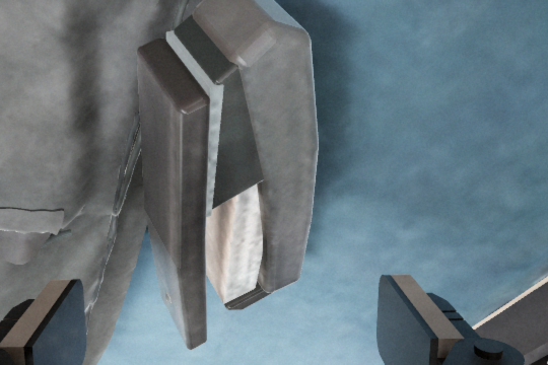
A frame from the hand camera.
If the end effector wanted to touch the black stapler, how should it shift along each of its own axes? Say it as you would aloud.
Left three millimetres; up thirty-one millimetres; forward fourteen millimetres.
What move do the gripper fingers need, in their own frame, to reach the spot at <91, 183>? Say it as you would aloud.
Left forty-four millimetres; up twenty-six millimetres; forward thirty-eight millimetres.
From the wrist cam's point of view, where is the spot at <288, 234> relative to the gripper's aim, horizontally and vertically? Say it as you would aloud.
Right twenty millimetres; up five millimetres.
How far are the pincers' tips from the spot at <340, 134>? Say it as you would aloud.
Eighty-six millimetres.
Quick check: fingertips to the spot at <288, 234>, along the approach axis, how far? Say it as you would aloud.
Forty-six millimetres.
